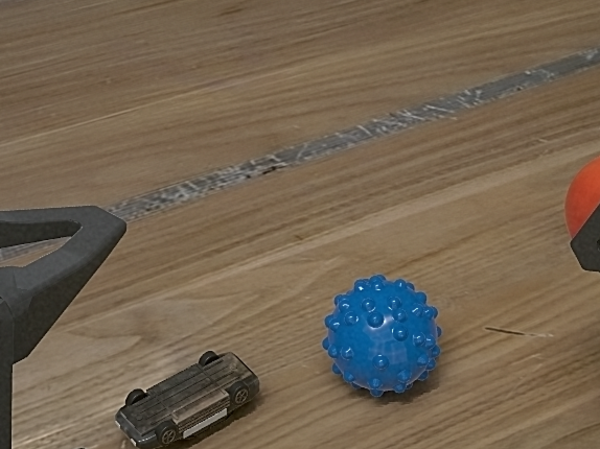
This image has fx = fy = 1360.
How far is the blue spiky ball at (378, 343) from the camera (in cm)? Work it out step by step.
Real size ≈ 5.9 cm
Edges: (360, 388), (405, 283)
Size in the image = √((405 − 360)² + (388 − 283)²) = 114 px
Depth = focal length × real size ÷ size in the image = 1360 × 5.9 ÷ 114 = 70.4 cm
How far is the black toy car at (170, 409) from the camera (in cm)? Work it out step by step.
Real size ≈ 7.1 cm
Edges: (125, 434), (249, 368)
Size in the image = √((249 − 125)² + (434 − 368)²) = 140 px
Depth = focal length × real size ÷ size in the image = 1360 × 7.1 ÷ 140 = 69.0 cm
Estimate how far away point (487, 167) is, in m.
0.874
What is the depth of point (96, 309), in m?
0.750
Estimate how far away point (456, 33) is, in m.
0.995
